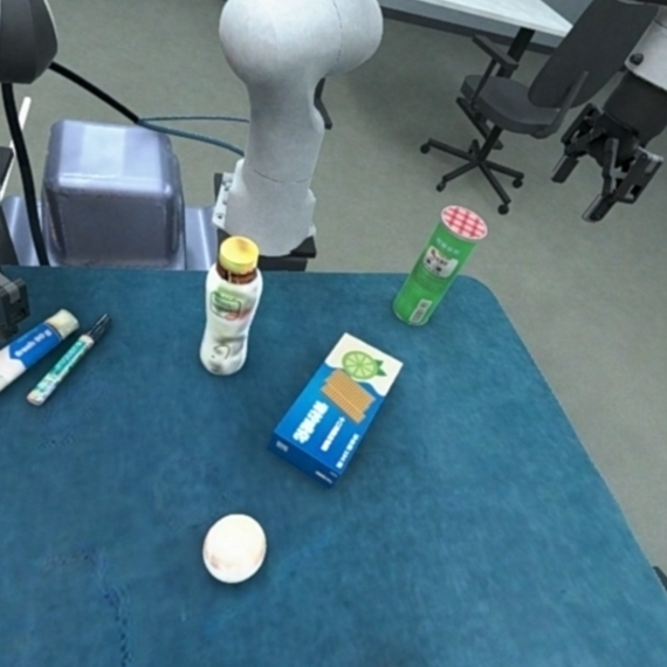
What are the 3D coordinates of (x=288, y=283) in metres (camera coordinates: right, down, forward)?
(-0.075, -0.084, 0.796)

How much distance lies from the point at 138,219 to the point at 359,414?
53.9cm

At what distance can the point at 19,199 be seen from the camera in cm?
119.0

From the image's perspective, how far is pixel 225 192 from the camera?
87.3 cm

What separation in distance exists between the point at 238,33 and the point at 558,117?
211.4 cm

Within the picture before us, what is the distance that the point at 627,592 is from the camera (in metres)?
0.624

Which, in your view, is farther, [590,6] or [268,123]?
[590,6]

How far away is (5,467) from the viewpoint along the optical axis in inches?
20.40

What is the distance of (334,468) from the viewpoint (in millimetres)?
564

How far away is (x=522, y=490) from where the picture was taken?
2.213ft

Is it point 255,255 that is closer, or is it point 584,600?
point 255,255

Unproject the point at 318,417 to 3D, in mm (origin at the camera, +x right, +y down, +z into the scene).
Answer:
(-18, 104, 600)

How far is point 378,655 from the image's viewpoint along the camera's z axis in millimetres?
506

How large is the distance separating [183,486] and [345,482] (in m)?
0.197

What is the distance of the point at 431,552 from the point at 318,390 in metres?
0.240

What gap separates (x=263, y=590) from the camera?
0.514 metres

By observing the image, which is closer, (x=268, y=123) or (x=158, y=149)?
(x=268, y=123)
